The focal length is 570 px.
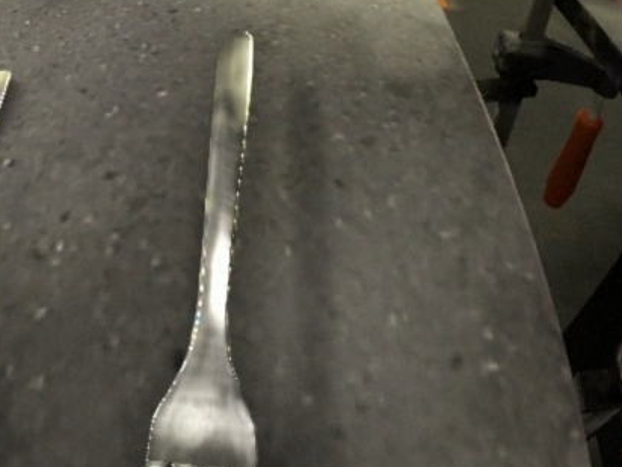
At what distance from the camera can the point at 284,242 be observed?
0.15 meters

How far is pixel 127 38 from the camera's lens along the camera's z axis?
0.717 feet

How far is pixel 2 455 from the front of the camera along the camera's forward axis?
10.7cm

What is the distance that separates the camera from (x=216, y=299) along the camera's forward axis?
0.12 meters

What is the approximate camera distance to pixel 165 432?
0.10 metres

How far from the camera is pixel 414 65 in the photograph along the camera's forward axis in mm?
217

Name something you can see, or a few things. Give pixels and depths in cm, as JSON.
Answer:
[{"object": "silver fork", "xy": [215, 425], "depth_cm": 10.4}]

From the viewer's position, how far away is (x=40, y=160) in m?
0.17

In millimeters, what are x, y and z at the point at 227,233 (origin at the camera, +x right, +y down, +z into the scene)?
(-19, 0, 131)

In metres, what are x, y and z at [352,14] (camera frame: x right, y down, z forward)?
(0.020, -0.098, 0.242)

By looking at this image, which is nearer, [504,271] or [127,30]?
[504,271]

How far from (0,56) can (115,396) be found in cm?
16.8

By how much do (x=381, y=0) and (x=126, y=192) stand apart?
0.530 ft

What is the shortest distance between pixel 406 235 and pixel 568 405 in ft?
0.21

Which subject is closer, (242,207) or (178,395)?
(178,395)

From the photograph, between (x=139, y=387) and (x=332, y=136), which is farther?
(x=332, y=136)

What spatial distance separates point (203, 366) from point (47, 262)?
6.3cm

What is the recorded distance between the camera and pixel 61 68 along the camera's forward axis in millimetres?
203
